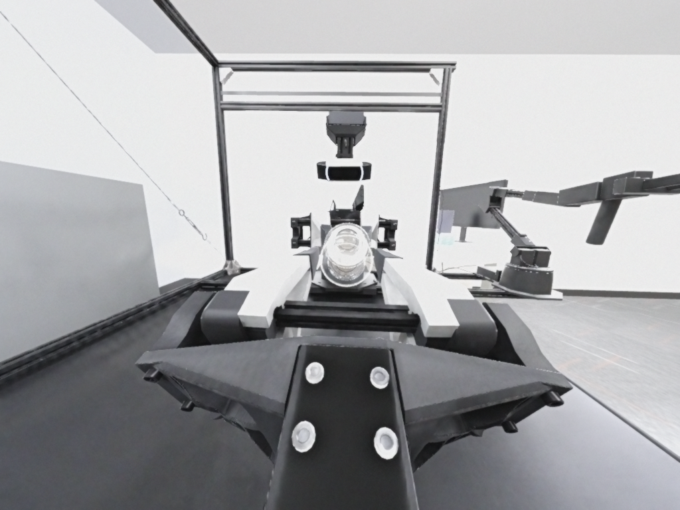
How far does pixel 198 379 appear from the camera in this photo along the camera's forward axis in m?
0.060

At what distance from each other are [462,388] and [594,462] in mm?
275

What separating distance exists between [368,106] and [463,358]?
2.466ft

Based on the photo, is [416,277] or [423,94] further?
[423,94]

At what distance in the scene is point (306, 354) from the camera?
2.27 inches

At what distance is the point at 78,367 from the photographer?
272 millimetres

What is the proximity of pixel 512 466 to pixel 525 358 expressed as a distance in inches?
7.81

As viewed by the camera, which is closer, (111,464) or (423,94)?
(111,464)

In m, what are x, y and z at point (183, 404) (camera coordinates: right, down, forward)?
(-0.069, 0.066, 0.087)

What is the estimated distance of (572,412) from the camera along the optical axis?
8.79 inches

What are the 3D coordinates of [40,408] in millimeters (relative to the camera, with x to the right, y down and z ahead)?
(-327, 168, 214)

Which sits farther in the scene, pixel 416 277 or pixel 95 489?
pixel 95 489

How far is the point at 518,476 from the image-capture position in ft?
0.546

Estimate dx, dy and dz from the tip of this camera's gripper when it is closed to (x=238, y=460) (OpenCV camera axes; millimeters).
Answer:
(-95, 178, 6)

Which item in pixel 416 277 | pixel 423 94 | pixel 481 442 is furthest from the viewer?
pixel 423 94

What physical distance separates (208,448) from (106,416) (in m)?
0.129

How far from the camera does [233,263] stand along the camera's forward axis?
0.722 m

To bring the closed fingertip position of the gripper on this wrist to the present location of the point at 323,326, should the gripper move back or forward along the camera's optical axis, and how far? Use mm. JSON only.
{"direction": "back", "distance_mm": 76}

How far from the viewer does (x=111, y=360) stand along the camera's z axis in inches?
11.26

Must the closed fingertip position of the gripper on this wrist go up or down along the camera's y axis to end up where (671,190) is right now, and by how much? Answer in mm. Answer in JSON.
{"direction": "up", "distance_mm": 109}

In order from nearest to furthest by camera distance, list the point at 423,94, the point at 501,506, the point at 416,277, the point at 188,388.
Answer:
the point at 188,388 < the point at 416,277 < the point at 501,506 < the point at 423,94

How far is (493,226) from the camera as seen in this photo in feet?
4.810

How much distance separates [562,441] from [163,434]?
1.284ft

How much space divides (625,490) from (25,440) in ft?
1.730

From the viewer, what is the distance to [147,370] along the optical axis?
0.237 ft

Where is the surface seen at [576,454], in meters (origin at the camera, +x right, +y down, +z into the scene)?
(0.220, 0.186, 0.183)

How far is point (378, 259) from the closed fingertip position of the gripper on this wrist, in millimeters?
29
